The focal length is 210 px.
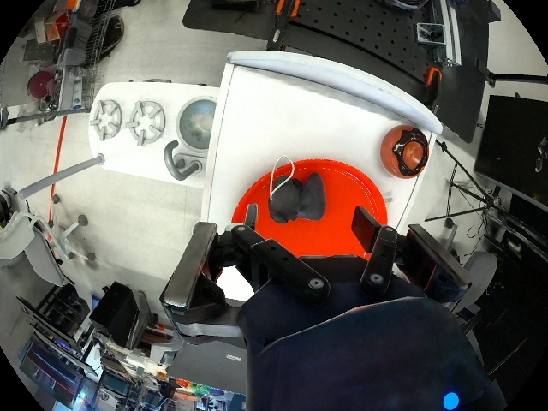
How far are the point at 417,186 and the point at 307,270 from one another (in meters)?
0.224

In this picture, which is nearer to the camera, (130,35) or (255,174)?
(255,174)

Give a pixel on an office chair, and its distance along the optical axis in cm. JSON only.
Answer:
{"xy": [45, 262], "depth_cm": 77.1}

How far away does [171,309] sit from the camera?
0.062 meters

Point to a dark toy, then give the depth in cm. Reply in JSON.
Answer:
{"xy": [284, 205], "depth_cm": 18.5}

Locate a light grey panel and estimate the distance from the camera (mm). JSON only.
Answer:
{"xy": [341, 76], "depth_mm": 143}

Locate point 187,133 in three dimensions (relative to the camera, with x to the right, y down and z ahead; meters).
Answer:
(-0.255, -0.214, 0.569)

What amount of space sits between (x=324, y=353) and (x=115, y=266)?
6.085 feet

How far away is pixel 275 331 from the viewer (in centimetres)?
6.1

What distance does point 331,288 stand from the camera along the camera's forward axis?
79 millimetres

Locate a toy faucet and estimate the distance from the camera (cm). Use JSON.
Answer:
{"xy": [199, 169], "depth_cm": 57.0}

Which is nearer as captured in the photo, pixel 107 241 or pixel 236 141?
pixel 236 141

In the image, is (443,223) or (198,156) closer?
(198,156)

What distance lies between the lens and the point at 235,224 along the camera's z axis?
0.435ft

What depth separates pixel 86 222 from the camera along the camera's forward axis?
3.763 feet

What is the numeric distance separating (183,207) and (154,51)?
2.905 feet

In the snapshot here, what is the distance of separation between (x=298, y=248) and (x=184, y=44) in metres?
1.101

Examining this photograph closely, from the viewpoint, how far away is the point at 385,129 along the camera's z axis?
0.655ft

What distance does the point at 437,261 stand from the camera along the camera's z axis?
87 mm

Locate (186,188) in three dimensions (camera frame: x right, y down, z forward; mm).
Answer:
(-474, -90, 1076)

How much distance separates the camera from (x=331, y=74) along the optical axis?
14.6cm
